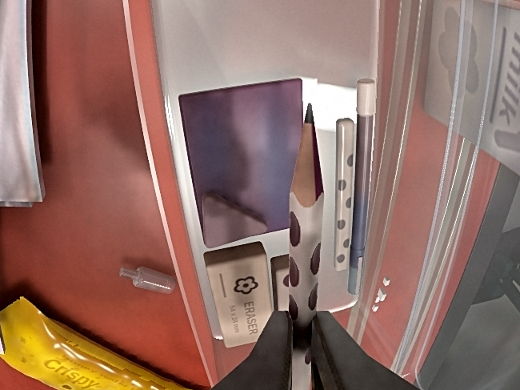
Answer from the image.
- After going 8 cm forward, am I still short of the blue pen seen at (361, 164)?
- No.
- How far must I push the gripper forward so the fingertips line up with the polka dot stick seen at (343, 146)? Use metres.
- Still 0.05 m.
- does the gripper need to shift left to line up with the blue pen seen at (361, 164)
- No.
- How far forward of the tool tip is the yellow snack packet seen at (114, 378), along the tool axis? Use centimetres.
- Approximately 3 cm.
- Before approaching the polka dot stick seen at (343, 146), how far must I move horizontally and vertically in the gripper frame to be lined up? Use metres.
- It's 0.02 m to the right and 0.04 m up.
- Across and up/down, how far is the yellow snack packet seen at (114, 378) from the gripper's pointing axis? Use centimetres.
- In the gripper's frame, pointing the fingers straight at the yellow snack packet seen at (114, 378) calls for a shift of 9 cm to the left and 7 cm down.
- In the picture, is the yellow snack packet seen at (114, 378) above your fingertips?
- No.
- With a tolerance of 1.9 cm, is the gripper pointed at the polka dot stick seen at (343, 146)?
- No.
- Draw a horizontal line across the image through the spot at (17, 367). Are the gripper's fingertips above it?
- Yes.
